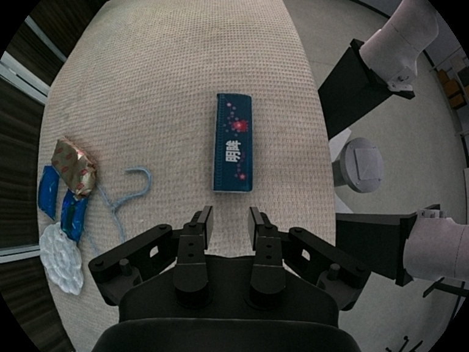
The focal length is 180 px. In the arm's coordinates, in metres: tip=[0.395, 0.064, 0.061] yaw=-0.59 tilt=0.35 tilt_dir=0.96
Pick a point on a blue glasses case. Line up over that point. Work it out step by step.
Blue glasses case: pixel (235, 143)
Going straight down, the gripper lands at: (230, 212)
Gap right in the picture ≈ 0.005 m
Gap up in the picture ≈ 0.099 m
Picture right, in the arm's axes = (cos(yaw), sin(yaw)) = (cos(-0.59), sin(-0.59)) = (0.831, -0.556)
Picture up, in the arm's axes = (-sin(yaw), cos(yaw)) = (0.556, 0.831)
Move = gap right × picture right + gap up × picture up = 0.005 × (0.831, -0.556) + 0.099 × (0.556, 0.831) = (0.059, 0.079) m
Goal = tip + move = (0.395, 0.064) + (0.059, 0.079) = (0.454, 0.143) m
Length of the move = √(0.059² + 0.079²) = 0.099 m
Lined up already (within 0.02 m)? 0.099 ≥ 0.02, so no
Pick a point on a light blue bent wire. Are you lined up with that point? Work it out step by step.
Light blue bent wire: pixel (128, 169)
Going straight down, the gripper lands at: (230, 212)
Gap right in the picture ≈ -0.181 m
Gap up in the picture ≈ 0.064 m
Picture right, in the arm's axes = (cos(yaw), sin(yaw)) = (cos(-0.59), sin(-0.59)) = (0.831, -0.556)
Picture up, in the arm's axes = (-sin(yaw), cos(yaw)) = (0.556, 0.831)
Move = gap right × picture right + gap up × picture up = -0.181 × (0.831, -0.556) + 0.064 × (0.556, 0.831) = (-0.115, 0.154) m
Goal = tip + move = (0.395, 0.064) + (-0.115, 0.154) = (0.280, 0.218) m
Length of the move = √((-0.115)² + 0.154²) = 0.192 m
Lined up (within 0.02 m)? 0.192 ≥ 0.02, so no
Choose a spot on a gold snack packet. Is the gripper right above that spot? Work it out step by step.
Gold snack packet: pixel (65, 161)
Going straight down, the gripper lands at: (230, 212)
Gap right in the picture ≈ -0.331 m
Gap up in the picture ≈ 0.074 m
Picture right, in the arm's axes = (cos(yaw), sin(yaw)) = (cos(-0.59), sin(-0.59)) = (0.831, -0.556)
Picture up, in the arm's axes = (-sin(yaw), cos(yaw)) = (0.556, 0.831)
Move = gap right × picture right + gap up × picture up = -0.331 × (0.831, -0.556) + 0.074 × (0.556, 0.831) = (-0.234, 0.246) m
Goal = tip + move = (0.395, 0.064) + (-0.234, 0.246) = (0.161, 0.310) m
Length of the move = √((-0.234)² + 0.246²) = 0.340 m
Lined up (within 0.02 m)? 0.340 ≥ 0.02, so no
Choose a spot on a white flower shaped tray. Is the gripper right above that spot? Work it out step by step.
White flower shaped tray: pixel (61, 257)
Going straight down, the gripper lands at: (230, 212)
Gap right in the picture ≈ -0.384 m
Gap up in the picture ≈ -0.140 m
Picture right, in the arm's axes = (cos(yaw), sin(yaw)) = (cos(-0.59), sin(-0.59)) = (0.831, -0.556)
Picture up, in the arm's axes = (-sin(yaw), cos(yaw)) = (0.556, 0.831)
Move = gap right × picture right + gap up × picture up = -0.384 × (0.831, -0.556) + (-0.140) × (0.556, 0.831) = (-0.397, 0.097) m
Goal = tip + move = (0.395, 0.064) + (-0.397, 0.097) = (-0.002, 0.161) m
Length of the move = √((-0.397)² + 0.097²) = 0.409 m
Lined up (within 0.02 m)? 0.409 ≥ 0.02, so no
